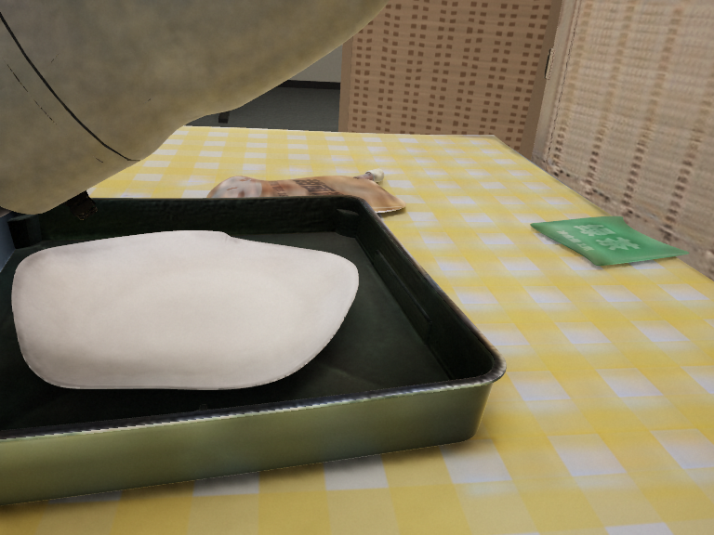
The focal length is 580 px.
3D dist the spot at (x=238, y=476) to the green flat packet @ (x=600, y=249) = 38 centimetres.
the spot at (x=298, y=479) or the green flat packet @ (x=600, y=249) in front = The spot at (x=298, y=479).
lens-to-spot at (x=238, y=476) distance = 25 centimetres.
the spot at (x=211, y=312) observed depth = 36 centimetres.
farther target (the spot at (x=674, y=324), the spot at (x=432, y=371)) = The spot at (x=674, y=324).
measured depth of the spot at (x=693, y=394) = 32 centimetres.
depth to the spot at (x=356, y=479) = 25 centimetres.
